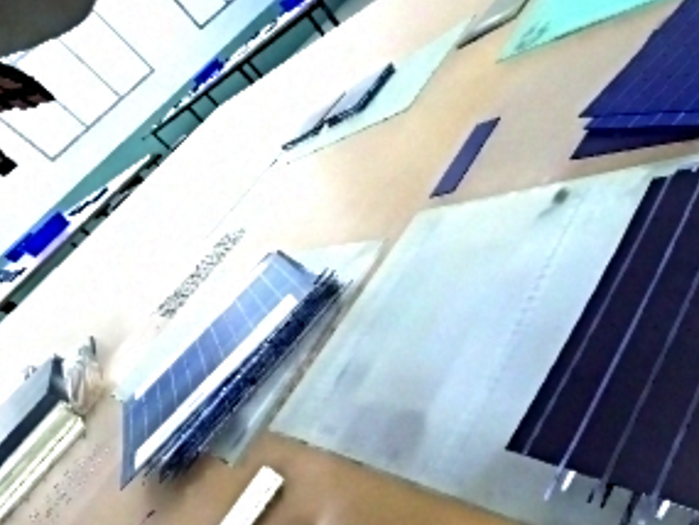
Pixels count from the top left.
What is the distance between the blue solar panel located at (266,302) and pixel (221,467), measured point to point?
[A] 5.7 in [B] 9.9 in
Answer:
A
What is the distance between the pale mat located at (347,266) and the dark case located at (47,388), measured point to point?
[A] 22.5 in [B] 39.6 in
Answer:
A
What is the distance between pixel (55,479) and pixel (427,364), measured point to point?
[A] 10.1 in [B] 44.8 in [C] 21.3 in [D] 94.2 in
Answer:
C
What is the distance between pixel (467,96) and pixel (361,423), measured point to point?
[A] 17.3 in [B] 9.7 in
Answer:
A
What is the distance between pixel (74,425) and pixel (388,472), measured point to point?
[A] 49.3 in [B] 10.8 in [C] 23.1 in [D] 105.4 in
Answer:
C
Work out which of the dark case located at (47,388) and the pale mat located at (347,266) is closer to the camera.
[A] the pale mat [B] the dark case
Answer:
A
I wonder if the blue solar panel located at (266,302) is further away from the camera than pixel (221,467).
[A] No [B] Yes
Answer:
B
